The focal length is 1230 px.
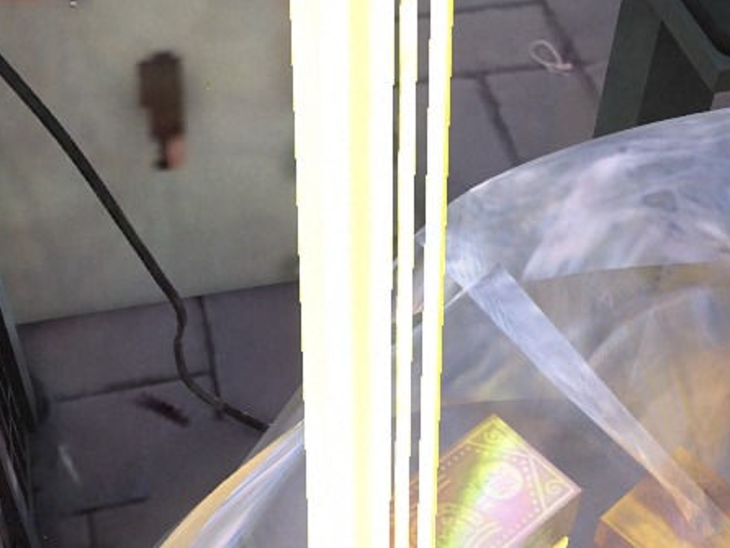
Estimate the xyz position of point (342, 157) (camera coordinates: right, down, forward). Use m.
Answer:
(-0.003, -0.016, 0.170)

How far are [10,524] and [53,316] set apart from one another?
264 mm

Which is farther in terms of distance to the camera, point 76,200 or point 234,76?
point 76,200

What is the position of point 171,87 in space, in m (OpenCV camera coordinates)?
(-0.125, -0.121, 0.797)

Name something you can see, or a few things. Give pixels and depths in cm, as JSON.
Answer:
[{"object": "black cable", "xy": [76, 157], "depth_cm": 61.7}]

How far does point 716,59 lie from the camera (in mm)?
517

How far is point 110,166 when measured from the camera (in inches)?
33.29

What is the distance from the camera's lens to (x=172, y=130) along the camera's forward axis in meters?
0.830

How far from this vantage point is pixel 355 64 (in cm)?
14.6

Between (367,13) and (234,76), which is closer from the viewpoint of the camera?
(367,13)

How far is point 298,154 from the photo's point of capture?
149mm

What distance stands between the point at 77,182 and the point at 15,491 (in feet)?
0.737

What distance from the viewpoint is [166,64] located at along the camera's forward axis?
779 mm

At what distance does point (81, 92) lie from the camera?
77.9cm

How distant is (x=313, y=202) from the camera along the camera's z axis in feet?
0.544

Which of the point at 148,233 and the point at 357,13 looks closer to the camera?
the point at 357,13

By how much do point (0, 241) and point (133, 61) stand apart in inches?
7.99

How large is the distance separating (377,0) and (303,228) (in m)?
0.031
